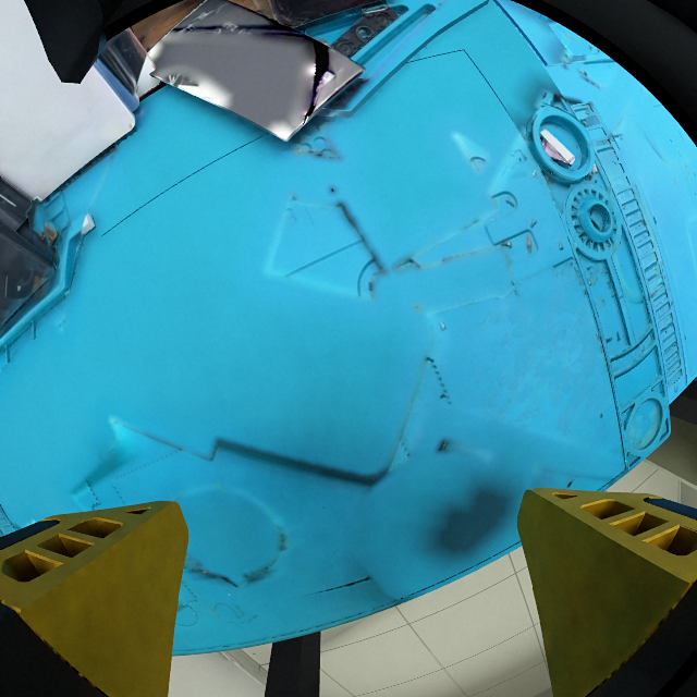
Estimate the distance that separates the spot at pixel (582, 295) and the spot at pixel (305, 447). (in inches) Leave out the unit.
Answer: 6.0
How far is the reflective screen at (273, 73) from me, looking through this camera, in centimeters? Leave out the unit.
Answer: 12.4
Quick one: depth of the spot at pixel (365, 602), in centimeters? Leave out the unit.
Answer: 16.9
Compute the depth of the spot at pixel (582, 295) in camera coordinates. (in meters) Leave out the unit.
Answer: 0.154
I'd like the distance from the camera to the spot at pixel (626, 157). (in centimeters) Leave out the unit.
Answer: 14.8
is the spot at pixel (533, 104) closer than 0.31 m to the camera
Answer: Yes.
